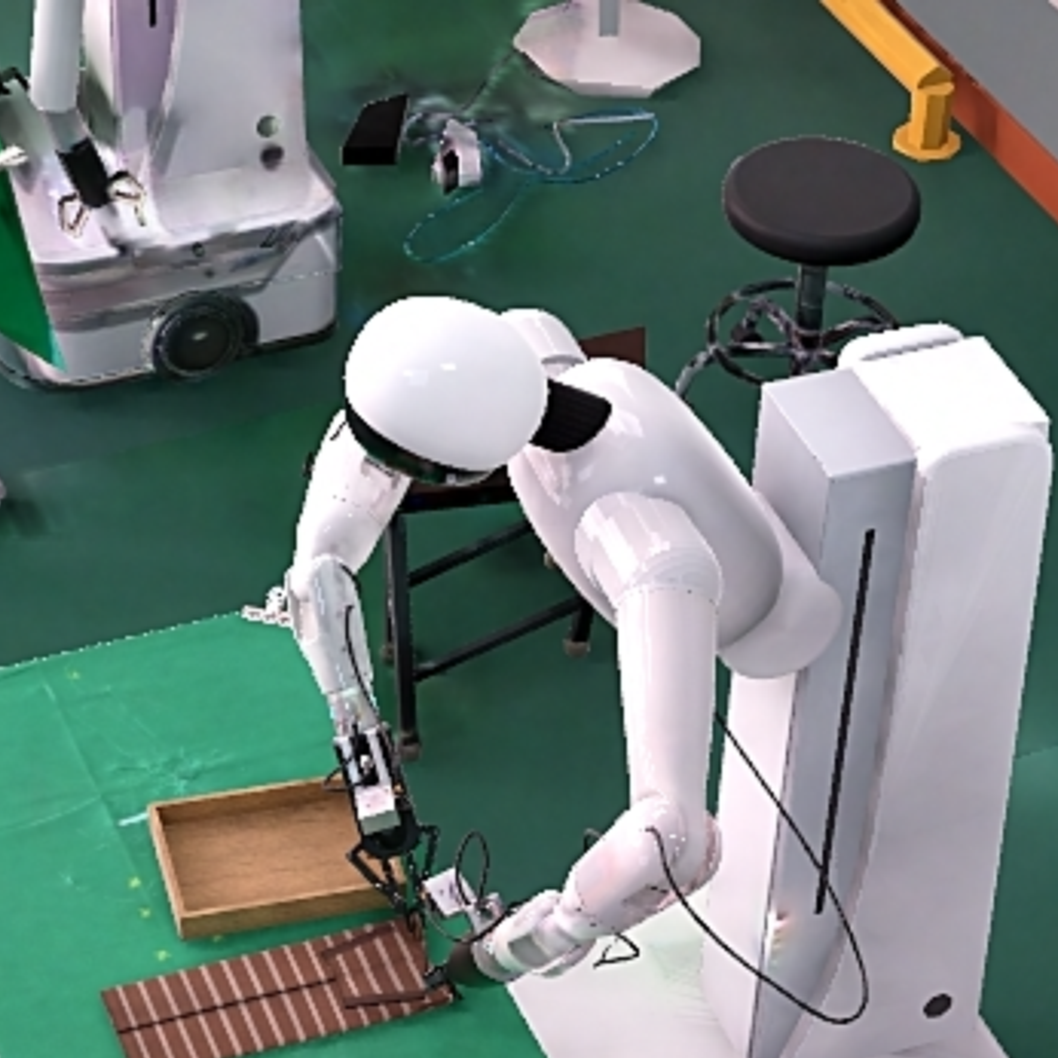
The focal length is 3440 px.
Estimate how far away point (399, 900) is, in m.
4.167
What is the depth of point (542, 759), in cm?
544.5
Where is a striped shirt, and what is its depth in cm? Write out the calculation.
Location: (279, 1004)
Edges: (119, 1039), (427, 956)
Apparent span = sqrt((427 - 119)**2 + (1039 - 956)**2) = 319 px
Real span ~ 38.4 cm
Distance from the camera = focal length * real span / apparent span = 3440 * 38.4 / 319 = 414.1 cm
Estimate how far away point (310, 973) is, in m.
4.126
